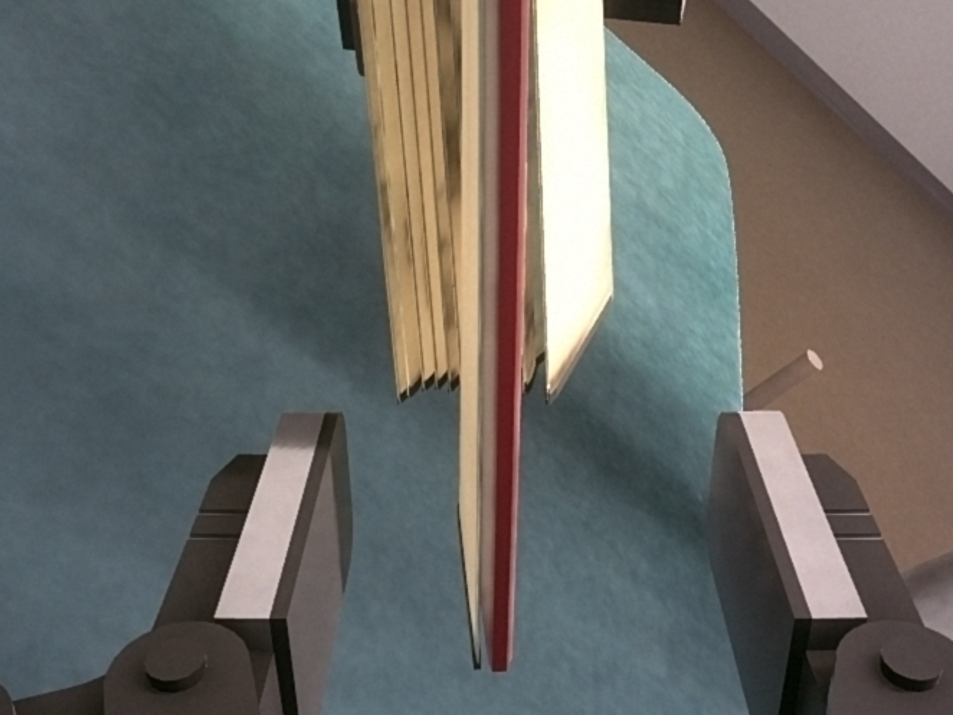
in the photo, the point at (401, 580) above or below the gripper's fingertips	below
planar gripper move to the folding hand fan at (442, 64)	left 1.2 centimetres, up 4.0 centimetres
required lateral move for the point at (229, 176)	left
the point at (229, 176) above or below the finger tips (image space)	above
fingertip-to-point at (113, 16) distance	43.4 centimetres
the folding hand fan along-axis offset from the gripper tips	4.3 centimetres
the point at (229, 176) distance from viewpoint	49.2 centimetres
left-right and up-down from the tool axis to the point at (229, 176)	left 12.1 centimetres, down 9.9 centimetres
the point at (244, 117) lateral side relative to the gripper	left
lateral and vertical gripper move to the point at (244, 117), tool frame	left 12.1 centimetres, down 8.7 centimetres
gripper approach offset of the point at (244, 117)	39.4 centimetres
